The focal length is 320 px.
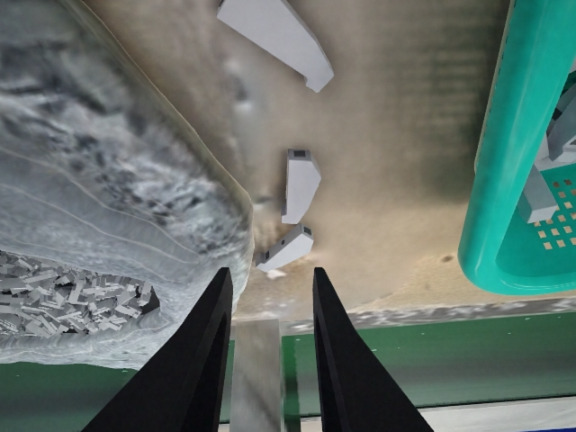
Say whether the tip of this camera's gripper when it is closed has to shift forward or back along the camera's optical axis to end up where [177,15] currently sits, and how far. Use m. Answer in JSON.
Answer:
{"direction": "back", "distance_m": 0.018}

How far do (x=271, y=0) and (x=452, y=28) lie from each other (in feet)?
0.209

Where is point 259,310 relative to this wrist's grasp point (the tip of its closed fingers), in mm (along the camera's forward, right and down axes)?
(136, -17, 53)

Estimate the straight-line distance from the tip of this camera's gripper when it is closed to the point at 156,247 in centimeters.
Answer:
5.0

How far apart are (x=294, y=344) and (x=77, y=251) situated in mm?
266

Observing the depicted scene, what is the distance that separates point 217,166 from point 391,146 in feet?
0.256

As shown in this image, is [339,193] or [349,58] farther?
[339,193]

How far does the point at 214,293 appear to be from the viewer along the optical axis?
0.329 ft

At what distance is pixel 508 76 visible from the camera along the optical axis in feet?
0.233

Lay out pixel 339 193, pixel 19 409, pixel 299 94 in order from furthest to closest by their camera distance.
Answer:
1. pixel 19 409
2. pixel 339 193
3. pixel 299 94

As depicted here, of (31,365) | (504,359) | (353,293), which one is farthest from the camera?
(504,359)

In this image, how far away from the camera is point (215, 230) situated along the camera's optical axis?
13.8 cm

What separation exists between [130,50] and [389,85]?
0.311 feet

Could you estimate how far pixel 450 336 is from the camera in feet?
1.146

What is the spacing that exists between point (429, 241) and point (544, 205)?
0.088 m

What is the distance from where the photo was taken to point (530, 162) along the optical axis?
85 mm

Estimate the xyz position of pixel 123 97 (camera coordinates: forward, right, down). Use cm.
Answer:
(10.1, -5.2, -3.7)

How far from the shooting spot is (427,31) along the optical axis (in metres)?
0.111

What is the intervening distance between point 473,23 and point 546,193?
6.6 centimetres

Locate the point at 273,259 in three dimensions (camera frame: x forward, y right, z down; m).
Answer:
(0.191, -0.009, 0.026)

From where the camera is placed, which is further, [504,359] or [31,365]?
[504,359]

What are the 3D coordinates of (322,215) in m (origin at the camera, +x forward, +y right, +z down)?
(0.177, 0.019, 0.000)

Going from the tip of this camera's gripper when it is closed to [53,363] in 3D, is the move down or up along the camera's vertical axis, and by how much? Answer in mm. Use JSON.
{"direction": "down", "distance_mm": 87}

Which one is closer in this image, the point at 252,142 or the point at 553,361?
the point at 252,142

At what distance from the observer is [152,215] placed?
0.415ft

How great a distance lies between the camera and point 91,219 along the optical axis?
0.115 metres

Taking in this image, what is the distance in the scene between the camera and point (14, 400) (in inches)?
17.12
